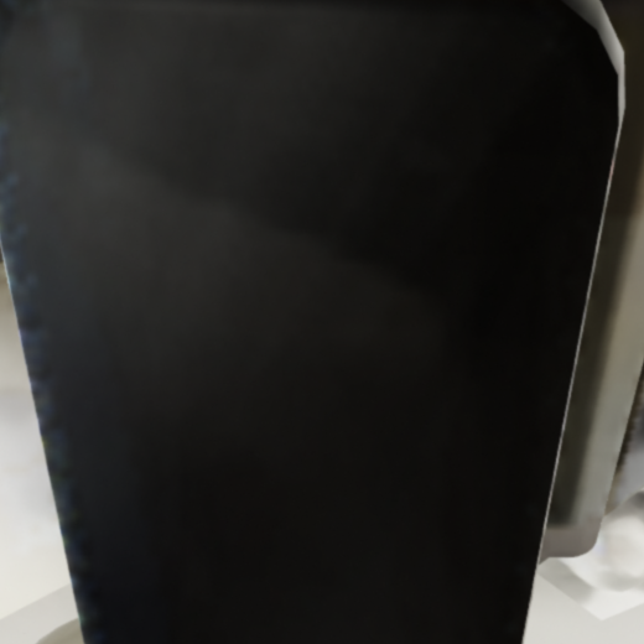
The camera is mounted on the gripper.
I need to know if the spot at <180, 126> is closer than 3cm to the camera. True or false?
false
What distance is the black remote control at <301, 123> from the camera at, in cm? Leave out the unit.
6
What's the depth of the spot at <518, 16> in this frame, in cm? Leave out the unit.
6
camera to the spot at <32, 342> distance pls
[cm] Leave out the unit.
7
